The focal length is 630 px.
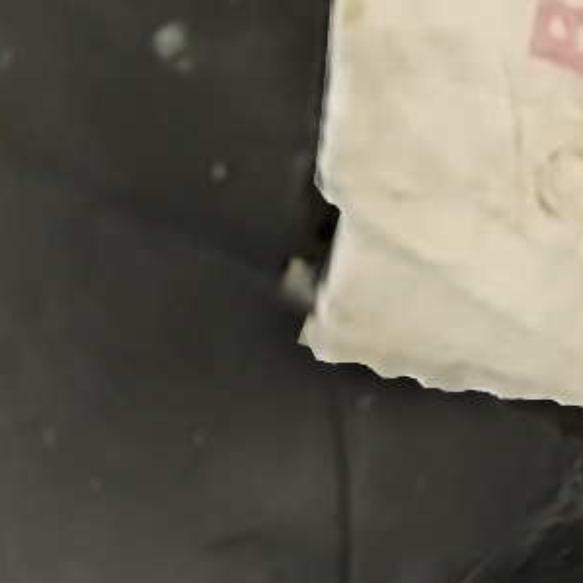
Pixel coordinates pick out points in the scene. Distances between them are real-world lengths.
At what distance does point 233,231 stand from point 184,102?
0.04 m

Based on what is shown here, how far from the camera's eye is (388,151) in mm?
146

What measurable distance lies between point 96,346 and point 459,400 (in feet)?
0.35

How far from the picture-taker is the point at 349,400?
17.9 centimetres

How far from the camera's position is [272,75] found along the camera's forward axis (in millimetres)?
156

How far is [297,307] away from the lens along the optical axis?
17.0 cm

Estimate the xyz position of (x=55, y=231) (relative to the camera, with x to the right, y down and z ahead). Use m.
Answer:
(-0.061, -0.016, 0.155)

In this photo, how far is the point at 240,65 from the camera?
0.15 meters

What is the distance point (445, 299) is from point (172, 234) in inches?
2.85

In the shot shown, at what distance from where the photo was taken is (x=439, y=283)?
0.510 ft

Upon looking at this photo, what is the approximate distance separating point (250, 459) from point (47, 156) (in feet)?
0.34

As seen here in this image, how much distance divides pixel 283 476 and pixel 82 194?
0.326ft

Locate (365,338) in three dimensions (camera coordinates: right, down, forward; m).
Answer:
(0.018, 0.011, 0.153)

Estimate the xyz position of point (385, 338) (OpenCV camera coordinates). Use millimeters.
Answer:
(23, 12, 155)

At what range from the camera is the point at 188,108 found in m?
0.15

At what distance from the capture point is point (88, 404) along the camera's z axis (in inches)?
6.54

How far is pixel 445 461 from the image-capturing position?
0.621 ft

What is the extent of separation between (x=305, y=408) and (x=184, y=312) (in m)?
0.04
